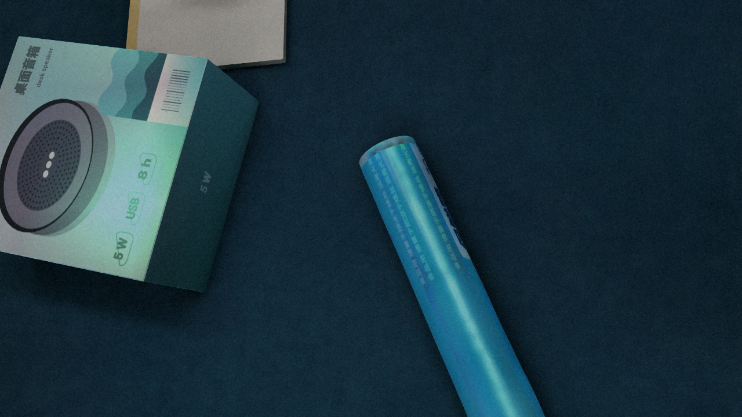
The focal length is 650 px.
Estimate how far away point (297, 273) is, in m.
0.497
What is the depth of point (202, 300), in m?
0.507
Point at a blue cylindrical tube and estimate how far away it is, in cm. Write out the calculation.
Position in the image: (419, 226)
Edges: (418, 300), (477, 272)
Apparent size = sqrt((477 - 418)**2 + (300 - 272)**2) = 65 px
Physical size ~ 4.4 cm
Depth = focal length * physical size / apparent size = 650 * 4.4 / 65 = 44.0 cm
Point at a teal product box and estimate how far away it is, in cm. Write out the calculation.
Position in the image: (130, 147)
Edges: (92, 270), (139, 50)
Apparent size = sqrt((139 - 92)**2 + (270 - 50)**2) = 225 px
Physical size ~ 16.4 cm
Depth = focal length * physical size / apparent size = 650 * 16.4 / 225 = 47.4 cm
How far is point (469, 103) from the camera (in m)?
0.504
